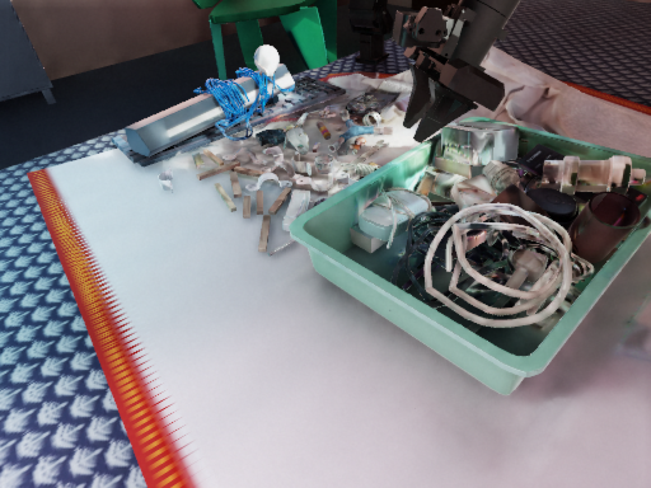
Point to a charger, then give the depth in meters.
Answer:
(404, 202), 0.515 meters

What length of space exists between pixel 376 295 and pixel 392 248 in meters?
0.119

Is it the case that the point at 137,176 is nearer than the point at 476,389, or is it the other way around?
the point at 476,389

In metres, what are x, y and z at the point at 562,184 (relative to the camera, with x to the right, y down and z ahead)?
(0.278, -0.069, 0.497)

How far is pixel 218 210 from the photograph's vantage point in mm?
602

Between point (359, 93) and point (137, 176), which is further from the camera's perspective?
point (359, 93)

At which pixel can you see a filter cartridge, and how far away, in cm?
[555, 178], 50.2 cm

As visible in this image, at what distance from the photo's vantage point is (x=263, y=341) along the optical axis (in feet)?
1.395

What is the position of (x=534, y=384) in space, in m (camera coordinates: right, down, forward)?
(0.187, 0.126, 0.379)

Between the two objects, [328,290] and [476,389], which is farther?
[328,290]

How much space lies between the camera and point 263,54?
76.5 cm

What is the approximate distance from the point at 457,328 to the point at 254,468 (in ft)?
0.630

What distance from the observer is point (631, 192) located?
494 mm

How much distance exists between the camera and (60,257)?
0.544 m

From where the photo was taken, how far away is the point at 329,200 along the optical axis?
501mm

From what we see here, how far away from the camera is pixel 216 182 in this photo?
0.653 metres

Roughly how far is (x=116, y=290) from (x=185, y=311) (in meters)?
0.098

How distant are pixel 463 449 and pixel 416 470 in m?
0.042

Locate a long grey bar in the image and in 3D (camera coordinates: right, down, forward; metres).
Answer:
(155, 132), at (-0.272, -0.178, 0.679)

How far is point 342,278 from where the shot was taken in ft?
1.483
